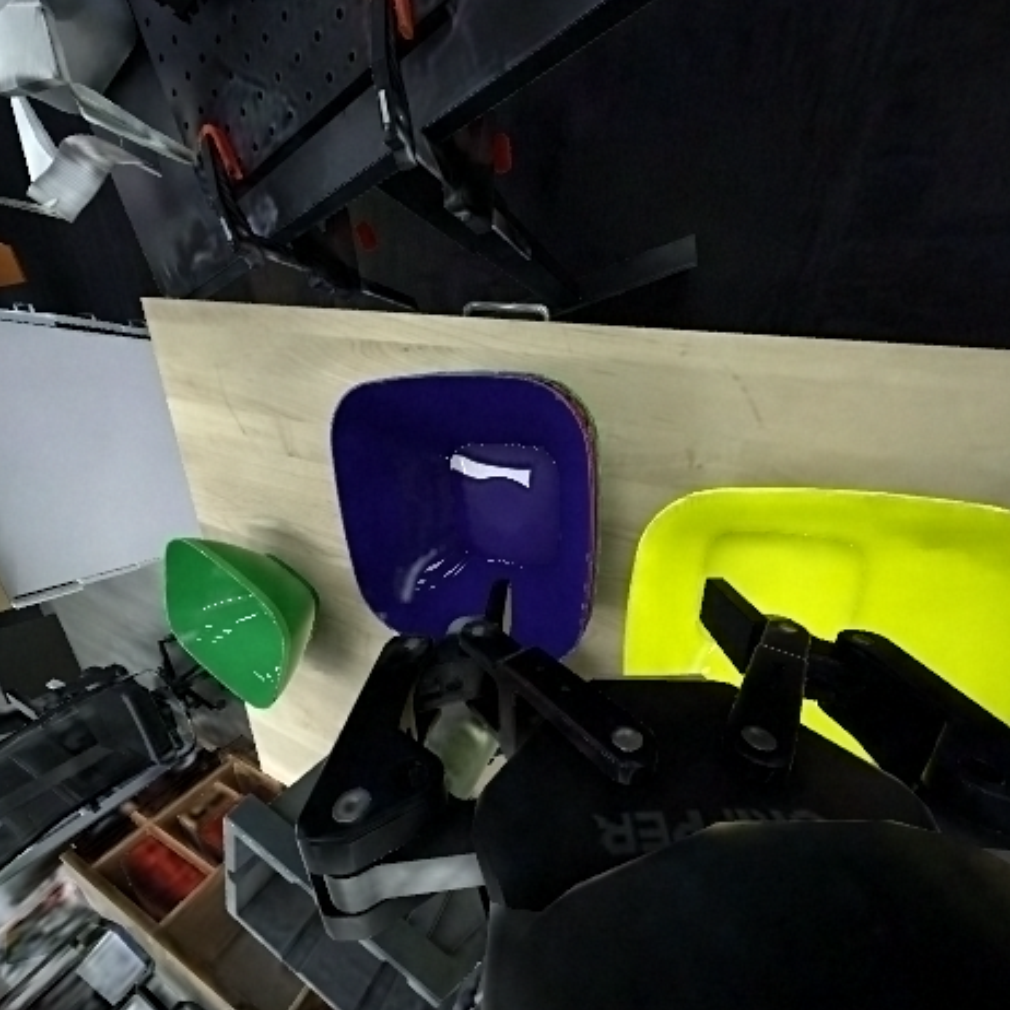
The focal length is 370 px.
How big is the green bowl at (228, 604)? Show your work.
Physical span ≈ 20.2 cm
Edge pixels: (164, 551), (299, 660)
Span in pixels = √((299 - 164)² + (660 - 551)²) = 174 px
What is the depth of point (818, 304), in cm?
87.6
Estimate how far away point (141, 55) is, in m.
0.359
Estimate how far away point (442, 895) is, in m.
0.416
